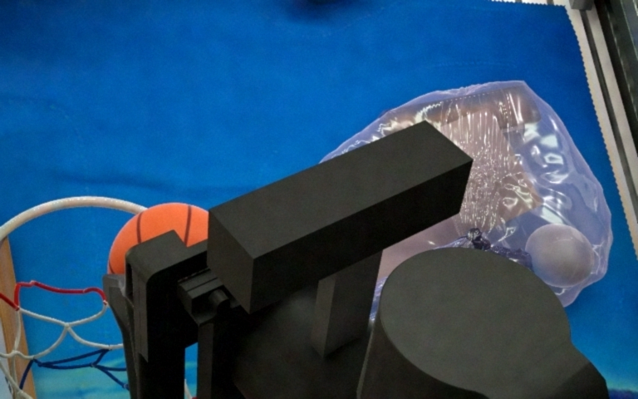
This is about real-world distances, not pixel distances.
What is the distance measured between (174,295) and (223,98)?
49.9 centimetres

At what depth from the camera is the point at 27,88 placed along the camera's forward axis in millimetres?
784

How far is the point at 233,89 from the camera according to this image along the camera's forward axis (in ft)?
2.809

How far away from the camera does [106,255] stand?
760mm

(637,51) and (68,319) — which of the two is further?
(637,51)

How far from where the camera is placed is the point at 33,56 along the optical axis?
79.6 cm

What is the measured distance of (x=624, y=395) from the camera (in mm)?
897

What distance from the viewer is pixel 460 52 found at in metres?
0.970

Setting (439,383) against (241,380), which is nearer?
(439,383)

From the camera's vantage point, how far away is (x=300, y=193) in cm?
31.9

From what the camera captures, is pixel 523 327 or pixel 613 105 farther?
pixel 613 105

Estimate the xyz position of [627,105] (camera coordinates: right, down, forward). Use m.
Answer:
(0.318, -0.097, 1.031)

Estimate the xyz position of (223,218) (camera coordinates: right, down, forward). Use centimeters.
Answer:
(-2.9, 0.6, 30.7)

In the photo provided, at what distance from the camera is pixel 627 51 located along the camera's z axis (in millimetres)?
1030

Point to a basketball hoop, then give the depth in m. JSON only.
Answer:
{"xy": [14, 332], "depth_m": 0.690}

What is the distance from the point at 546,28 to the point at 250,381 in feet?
2.431

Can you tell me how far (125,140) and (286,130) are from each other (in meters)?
0.141

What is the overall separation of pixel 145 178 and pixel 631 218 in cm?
48.2
